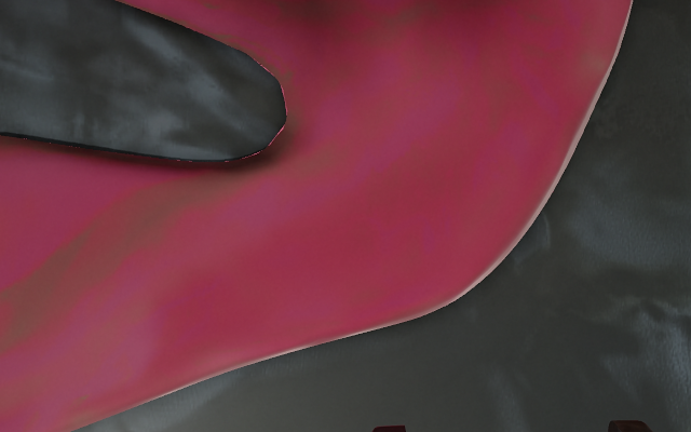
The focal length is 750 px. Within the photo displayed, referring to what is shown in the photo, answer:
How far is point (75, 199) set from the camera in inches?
12.68

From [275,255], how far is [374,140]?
75mm

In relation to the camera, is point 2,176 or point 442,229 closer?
point 2,176

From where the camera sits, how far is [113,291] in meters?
0.328

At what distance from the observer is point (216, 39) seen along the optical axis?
1.138ft

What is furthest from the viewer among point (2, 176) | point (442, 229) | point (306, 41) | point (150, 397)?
point (442, 229)

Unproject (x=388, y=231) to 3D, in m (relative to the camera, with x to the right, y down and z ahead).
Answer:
(0.021, 0.008, 0.373)

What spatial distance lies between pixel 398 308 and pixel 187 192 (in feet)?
0.392

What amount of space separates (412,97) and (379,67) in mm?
23

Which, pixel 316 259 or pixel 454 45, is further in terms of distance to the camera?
pixel 454 45

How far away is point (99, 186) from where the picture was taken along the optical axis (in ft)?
1.069

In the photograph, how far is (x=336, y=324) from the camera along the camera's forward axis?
364 mm

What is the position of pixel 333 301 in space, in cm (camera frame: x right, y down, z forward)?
(-0.6, 4.2, 36.3)

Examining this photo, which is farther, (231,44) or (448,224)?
(448,224)

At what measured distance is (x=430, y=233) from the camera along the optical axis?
1.252 feet

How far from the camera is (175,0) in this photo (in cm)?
33.7

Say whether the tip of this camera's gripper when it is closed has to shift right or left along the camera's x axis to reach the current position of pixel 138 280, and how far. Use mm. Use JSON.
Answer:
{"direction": "left", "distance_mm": 126}

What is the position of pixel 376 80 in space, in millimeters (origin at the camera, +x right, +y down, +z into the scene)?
(15, -67, 371)

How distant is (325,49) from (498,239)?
134mm

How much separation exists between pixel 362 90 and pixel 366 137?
0.92 inches

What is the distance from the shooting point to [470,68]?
0.389 m

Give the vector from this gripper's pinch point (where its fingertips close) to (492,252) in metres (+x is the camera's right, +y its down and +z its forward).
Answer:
(0.044, -0.034, 0.234)

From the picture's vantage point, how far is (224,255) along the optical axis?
344 millimetres

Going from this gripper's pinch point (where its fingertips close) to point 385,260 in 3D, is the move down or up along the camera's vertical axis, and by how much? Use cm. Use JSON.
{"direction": "up", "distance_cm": 3.1}

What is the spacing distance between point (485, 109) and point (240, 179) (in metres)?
0.136

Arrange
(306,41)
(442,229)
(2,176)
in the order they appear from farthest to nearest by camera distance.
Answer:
1. (442,229)
2. (306,41)
3. (2,176)

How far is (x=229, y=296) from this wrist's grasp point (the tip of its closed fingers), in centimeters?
20.4
